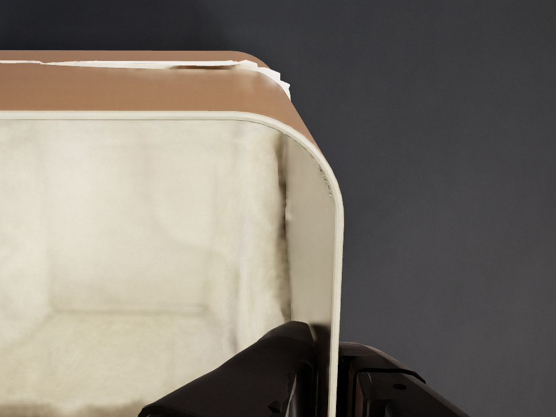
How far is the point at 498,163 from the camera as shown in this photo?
0.571ft

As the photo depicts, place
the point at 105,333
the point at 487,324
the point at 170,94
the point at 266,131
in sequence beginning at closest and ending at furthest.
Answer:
the point at 170,94
the point at 266,131
the point at 105,333
the point at 487,324

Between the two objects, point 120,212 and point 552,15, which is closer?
point 120,212

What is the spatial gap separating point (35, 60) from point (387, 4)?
0.277 ft

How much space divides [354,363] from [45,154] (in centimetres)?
8.7

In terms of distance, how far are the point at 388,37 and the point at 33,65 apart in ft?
0.290

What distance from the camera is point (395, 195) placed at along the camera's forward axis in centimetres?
17.5

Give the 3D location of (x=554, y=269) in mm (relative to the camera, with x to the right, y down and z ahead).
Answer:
(73, 16, 184)

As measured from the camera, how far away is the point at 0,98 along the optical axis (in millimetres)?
68

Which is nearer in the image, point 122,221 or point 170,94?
point 170,94

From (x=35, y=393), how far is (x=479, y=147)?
0.388 feet

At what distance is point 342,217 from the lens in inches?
2.59

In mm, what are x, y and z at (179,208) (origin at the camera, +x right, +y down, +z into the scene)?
(-21, 0, 143)

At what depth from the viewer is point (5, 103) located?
0.213ft

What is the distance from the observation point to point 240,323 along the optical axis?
0.142 m

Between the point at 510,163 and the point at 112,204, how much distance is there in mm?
99

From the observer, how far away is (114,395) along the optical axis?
137mm

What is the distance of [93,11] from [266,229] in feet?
0.231

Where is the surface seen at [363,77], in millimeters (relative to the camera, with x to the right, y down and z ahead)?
(20, -32, 165)

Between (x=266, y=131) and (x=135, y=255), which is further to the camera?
(x=135, y=255)

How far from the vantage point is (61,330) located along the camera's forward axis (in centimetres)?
14.6

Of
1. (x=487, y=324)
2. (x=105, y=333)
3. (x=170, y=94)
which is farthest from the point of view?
(x=487, y=324)

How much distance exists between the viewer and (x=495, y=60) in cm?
16.6
